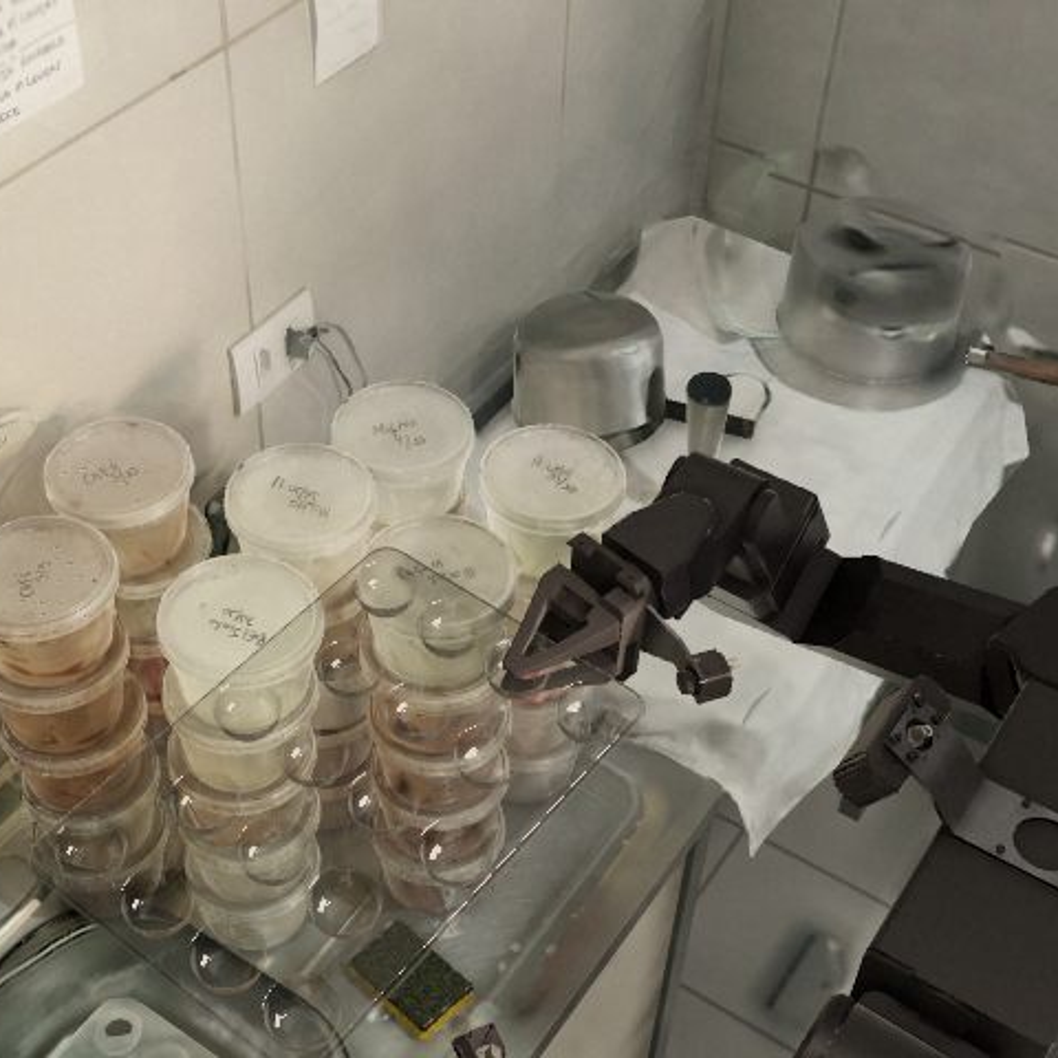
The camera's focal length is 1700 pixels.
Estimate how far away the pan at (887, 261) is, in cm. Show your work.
Physical size ≈ 20.8 cm
Edges: (789, 266), (961, 309)
Apparent size = √((961 - 789)² + (309 - 266)²) = 177 px
Depth = focal length · physical size / apparent size = 1700 · 20.8 / 177 = 199.8 cm
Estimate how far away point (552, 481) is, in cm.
135.6
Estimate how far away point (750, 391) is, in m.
2.031
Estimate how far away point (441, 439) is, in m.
1.400
